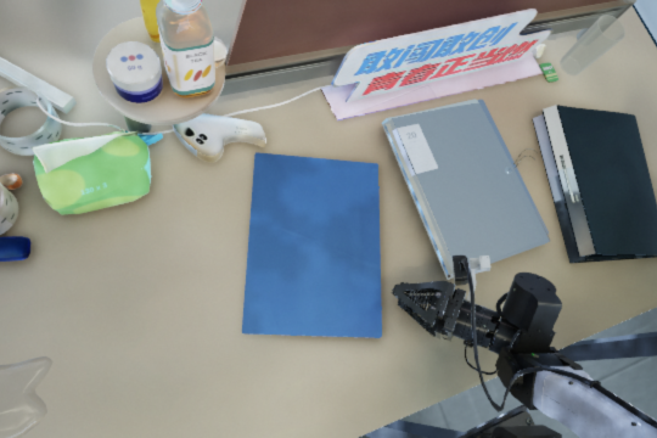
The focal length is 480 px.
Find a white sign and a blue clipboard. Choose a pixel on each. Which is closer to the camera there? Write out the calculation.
White sign: pixel (391, 78), depth ≈ 89.4 cm
Blue clipboard: pixel (309, 293), depth ≈ 79.2 cm
Compare the depths: 79.2 < 89.4
Closer: blue clipboard
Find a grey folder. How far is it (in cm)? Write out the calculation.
Pixel: (469, 157)
Edge pixels: (434, 109), (498, 260)
Span in the image = sqrt((498 - 434)^2 + (260 - 109)^2) = 164 px
Real span ≈ 30.7 cm
Depth = focal length * real span / span in the image = 480 * 30.7 / 164 = 89.9 cm
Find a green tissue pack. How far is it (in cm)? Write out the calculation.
Pixel: (124, 179)
Edge pixels: (87, 137), (101, 209)
Span in the image = sqrt((101 - 87)^2 + (209 - 137)^2) = 73 px
Real span ≈ 11.2 cm
Depth = focal length * real span / span in the image = 480 * 11.2 / 73 = 73.6 cm
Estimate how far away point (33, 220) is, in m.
0.744
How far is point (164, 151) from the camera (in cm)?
82.5
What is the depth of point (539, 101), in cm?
104.0
